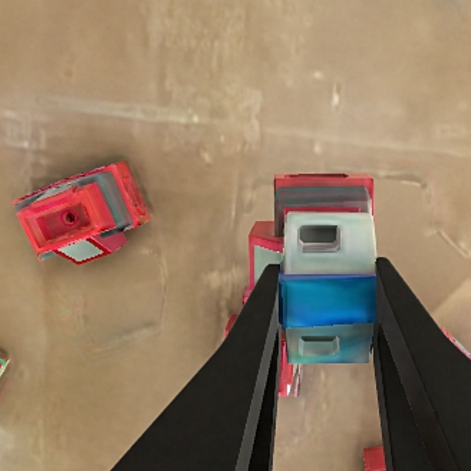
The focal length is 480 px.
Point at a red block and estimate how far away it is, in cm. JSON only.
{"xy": [98, 201], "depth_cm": 19.7}
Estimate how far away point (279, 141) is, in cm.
21.9
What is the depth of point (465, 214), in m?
0.226
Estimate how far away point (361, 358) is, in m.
0.118
